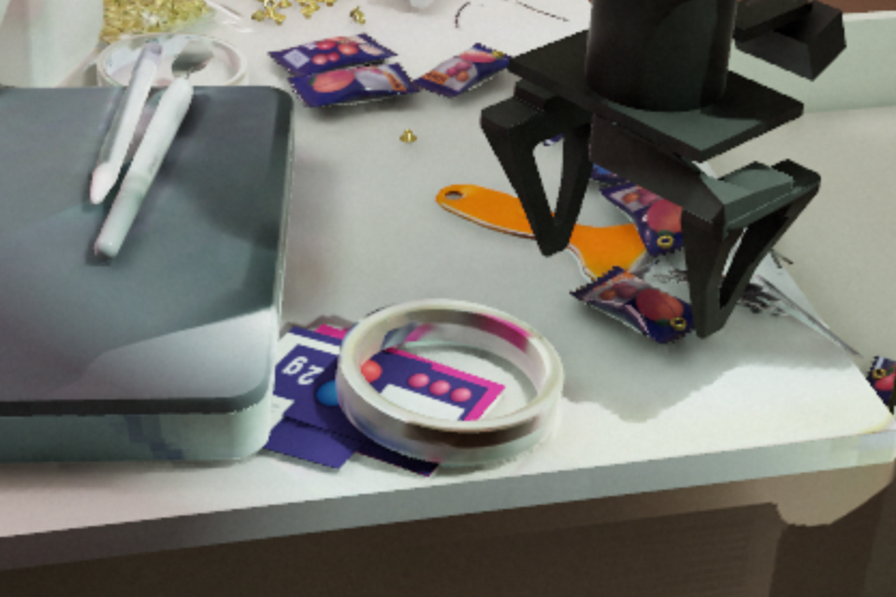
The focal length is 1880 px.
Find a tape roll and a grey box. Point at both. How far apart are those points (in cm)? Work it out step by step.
Tape roll: at (546, 370), depth ≈ 76.7 cm
Grey box: at (76, 445), depth ≈ 72.9 cm
Offset in the image plane ≈ 18.7 cm
Depth offset = 76.7 - 72.9 = 3.8 cm
Straight-line distance = √(offset in the image plane² + depth offset²) = √(18.7² + 3.8²) = 19.1 cm
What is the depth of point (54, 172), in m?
0.866
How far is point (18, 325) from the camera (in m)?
0.758
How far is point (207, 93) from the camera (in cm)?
93.8
